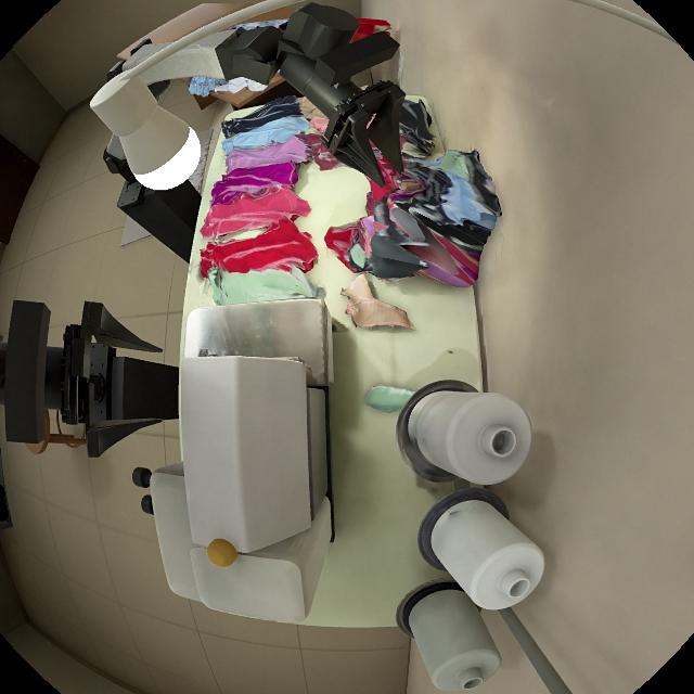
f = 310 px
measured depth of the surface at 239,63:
241 mm.
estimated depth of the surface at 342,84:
261 mm.
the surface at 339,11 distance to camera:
194 mm.
